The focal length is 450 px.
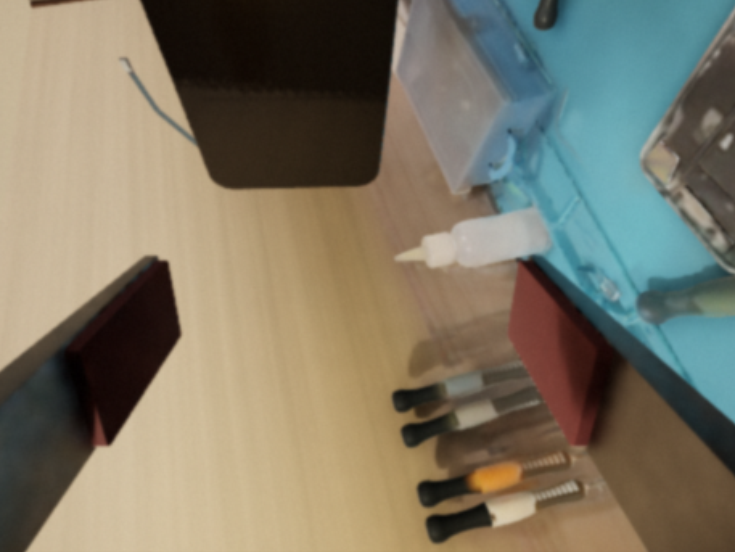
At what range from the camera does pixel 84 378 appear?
0.081 metres

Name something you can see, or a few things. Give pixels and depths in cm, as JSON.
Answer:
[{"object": "phone screen", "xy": [251, 42], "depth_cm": 14.4}, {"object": "blue parts box", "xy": [523, 87], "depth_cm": 30.2}, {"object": "black white screwdriver", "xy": [478, 515], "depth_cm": 29.0}, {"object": "white glue bottle", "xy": [486, 232], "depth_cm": 33.9}, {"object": "orange screwdriver", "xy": [489, 480], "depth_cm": 29.7}]

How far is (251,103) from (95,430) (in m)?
0.123

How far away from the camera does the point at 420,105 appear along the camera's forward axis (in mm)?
429

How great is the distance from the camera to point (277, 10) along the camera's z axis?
0.135 meters

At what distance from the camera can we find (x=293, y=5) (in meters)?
0.134

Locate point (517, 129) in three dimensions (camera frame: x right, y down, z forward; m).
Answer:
(0.108, -0.107, 0.327)

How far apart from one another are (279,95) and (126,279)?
93mm

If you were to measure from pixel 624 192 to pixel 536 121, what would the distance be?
0.314ft

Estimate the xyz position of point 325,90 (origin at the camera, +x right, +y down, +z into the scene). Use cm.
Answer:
(-1.6, -6.8, 16.2)

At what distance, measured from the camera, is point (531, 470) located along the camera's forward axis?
301 millimetres

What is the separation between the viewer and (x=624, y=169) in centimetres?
25.7

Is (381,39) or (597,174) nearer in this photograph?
(381,39)

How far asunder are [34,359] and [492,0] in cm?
39.2

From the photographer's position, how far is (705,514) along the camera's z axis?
61 millimetres

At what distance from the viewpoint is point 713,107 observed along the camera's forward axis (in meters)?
0.191

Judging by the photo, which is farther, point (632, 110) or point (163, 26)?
point (632, 110)

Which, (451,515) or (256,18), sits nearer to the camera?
(256,18)
